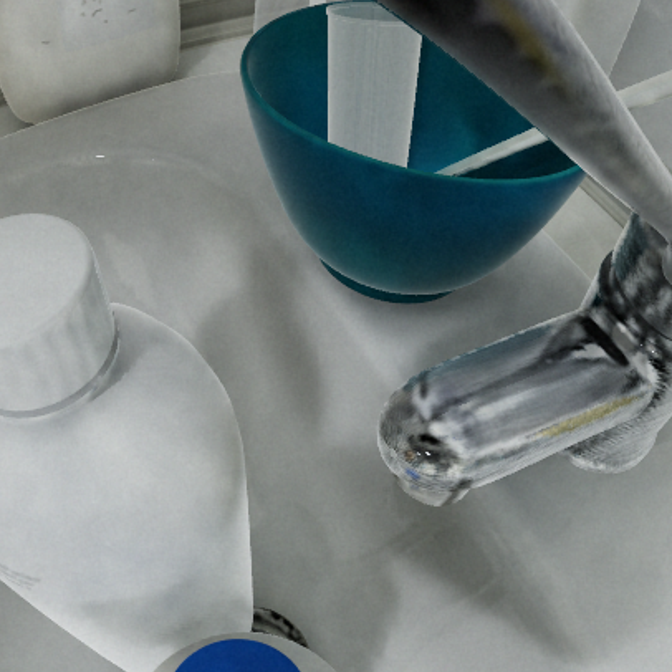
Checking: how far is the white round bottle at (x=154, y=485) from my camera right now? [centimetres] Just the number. 12.8
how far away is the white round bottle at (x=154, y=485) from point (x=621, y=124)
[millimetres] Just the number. 111
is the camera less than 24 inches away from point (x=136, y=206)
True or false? true
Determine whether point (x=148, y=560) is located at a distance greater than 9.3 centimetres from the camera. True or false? true
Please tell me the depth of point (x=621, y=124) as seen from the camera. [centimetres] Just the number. 4.9
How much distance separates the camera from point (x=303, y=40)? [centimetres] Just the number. 23.8
